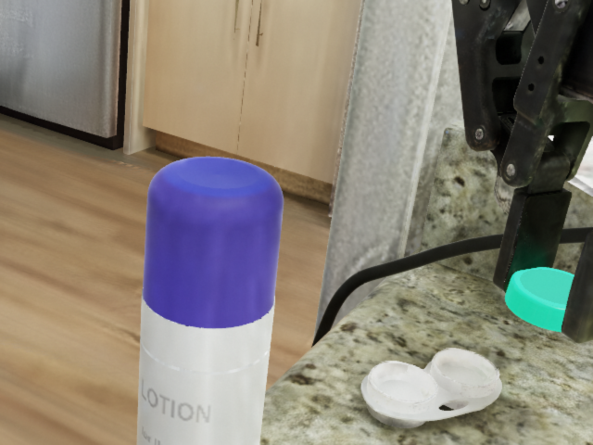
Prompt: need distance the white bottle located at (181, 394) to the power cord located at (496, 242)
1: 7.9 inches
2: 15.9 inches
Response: 1

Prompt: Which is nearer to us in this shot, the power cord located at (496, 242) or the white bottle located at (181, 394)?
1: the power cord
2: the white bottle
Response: 2

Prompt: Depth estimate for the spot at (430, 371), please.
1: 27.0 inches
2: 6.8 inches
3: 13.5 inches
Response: 3

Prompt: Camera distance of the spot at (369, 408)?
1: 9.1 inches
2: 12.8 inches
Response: 2

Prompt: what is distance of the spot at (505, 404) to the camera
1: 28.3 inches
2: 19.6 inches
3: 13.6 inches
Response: 3

